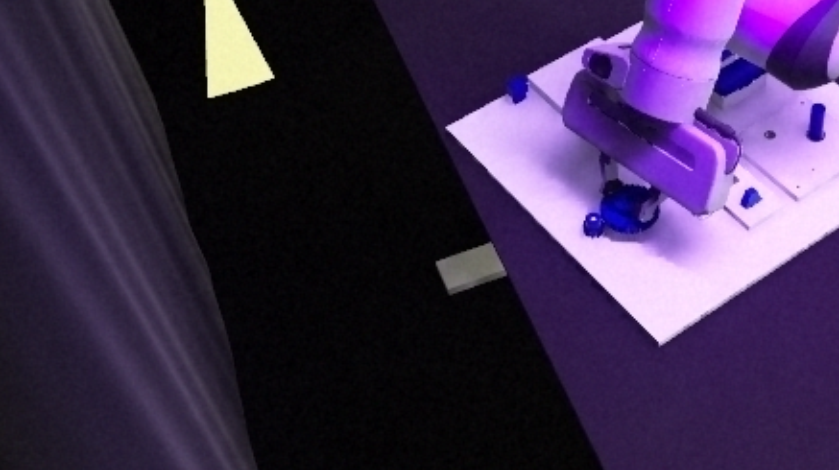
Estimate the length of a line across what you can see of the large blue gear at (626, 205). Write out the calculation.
Physical size ≈ 4.9 cm
Edge pixels: (618, 191), (642, 231)
Size in pixels = √((642 - 618)² + (231 - 191)²) = 47 px
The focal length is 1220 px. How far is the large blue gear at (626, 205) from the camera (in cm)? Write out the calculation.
Distance = focal length · physical size / size in pixels = 1220 · 4.9 / 47 = 127.2 cm
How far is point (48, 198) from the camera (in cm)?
99.3
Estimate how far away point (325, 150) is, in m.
2.417
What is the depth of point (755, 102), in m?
1.381
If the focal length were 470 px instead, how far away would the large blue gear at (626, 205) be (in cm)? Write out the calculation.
Distance = focal length · physical size / size in pixels = 470 · 4.9 / 47 = 49.0 cm
